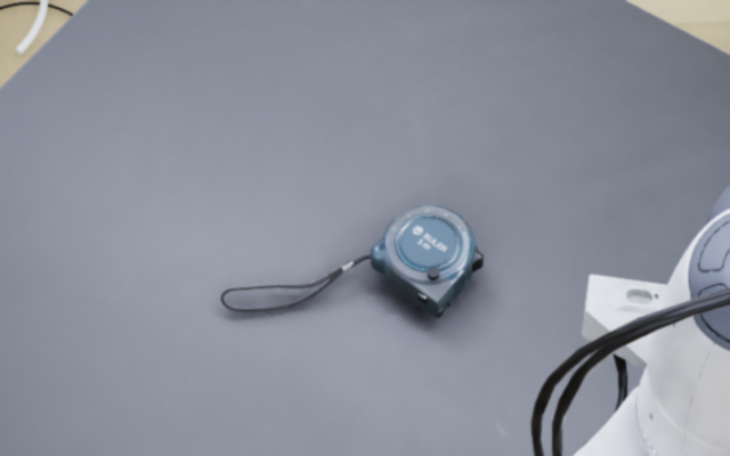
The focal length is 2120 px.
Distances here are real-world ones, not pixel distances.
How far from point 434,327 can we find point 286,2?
284mm

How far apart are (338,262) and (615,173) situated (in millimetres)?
198

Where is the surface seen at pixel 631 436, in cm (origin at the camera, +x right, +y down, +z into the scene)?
(13.1, 10.2, 104.5)

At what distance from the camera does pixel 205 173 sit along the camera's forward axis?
1.425m

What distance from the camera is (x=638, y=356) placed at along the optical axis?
1.109 m

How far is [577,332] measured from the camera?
4.455ft

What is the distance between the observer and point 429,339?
135.5cm

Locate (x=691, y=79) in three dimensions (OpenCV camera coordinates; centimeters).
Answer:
(22.6, -10.3, 146.8)

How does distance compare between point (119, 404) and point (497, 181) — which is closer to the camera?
point (119, 404)

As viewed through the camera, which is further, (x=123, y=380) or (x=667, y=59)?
(x=667, y=59)

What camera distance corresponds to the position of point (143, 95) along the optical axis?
4.791ft

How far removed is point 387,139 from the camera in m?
1.440

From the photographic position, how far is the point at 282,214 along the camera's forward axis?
1.407 metres

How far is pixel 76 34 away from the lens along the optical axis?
58.62 inches

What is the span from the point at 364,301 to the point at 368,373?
0.053 metres

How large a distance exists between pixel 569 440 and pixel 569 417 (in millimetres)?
16

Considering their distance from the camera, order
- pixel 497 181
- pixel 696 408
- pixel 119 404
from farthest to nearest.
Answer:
1. pixel 497 181
2. pixel 119 404
3. pixel 696 408
